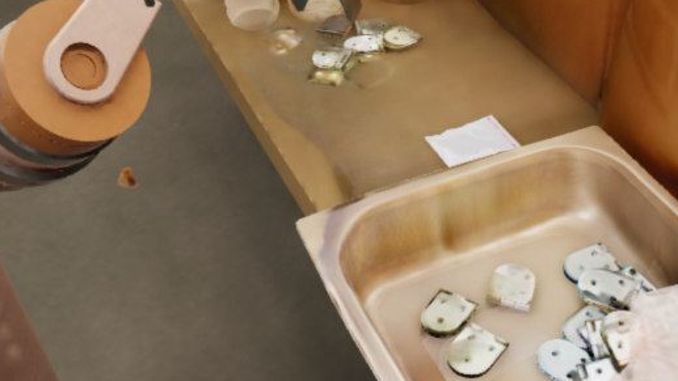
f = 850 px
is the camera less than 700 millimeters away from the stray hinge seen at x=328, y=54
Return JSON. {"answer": false}
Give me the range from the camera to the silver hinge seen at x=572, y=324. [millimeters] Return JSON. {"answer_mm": 617}
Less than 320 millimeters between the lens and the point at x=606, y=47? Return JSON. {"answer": false}
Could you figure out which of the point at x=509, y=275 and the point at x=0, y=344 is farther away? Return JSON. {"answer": "point at x=0, y=344"}
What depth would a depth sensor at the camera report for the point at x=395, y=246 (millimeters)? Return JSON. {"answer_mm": 658}
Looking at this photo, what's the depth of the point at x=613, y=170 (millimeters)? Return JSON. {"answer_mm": 654}
